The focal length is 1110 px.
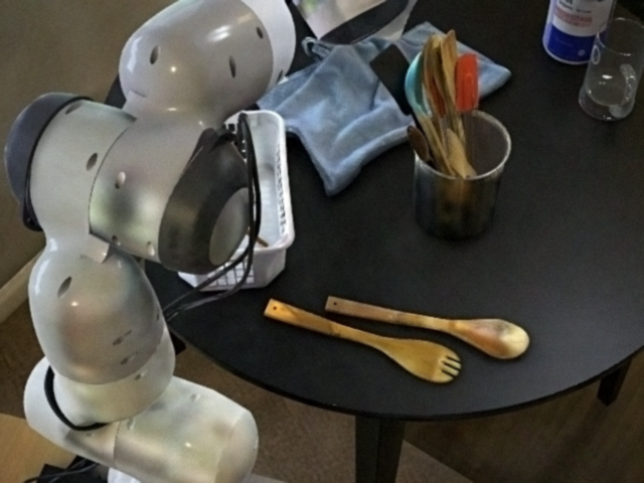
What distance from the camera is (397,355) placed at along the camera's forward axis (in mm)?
1597

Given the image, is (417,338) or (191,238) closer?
(191,238)

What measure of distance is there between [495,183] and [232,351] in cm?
46.3

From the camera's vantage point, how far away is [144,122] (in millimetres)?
899

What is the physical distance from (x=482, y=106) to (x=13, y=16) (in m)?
0.919

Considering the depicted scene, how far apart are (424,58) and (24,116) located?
31.21 inches

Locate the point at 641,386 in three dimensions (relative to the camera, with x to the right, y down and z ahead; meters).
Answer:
(0.703, 0.320, 2.438)

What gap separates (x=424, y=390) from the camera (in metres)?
1.573

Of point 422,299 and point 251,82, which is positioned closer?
point 251,82

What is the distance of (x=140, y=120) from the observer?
0.900 metres

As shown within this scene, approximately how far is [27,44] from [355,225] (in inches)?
33.91

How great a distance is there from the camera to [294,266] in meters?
1.707

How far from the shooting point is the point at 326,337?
1628mm

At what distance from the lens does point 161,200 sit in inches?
34.07

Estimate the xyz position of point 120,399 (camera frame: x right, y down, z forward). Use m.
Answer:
(-0.181, 0.142, 0.992)

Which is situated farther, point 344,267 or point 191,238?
point 344,267

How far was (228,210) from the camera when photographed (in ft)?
2.873
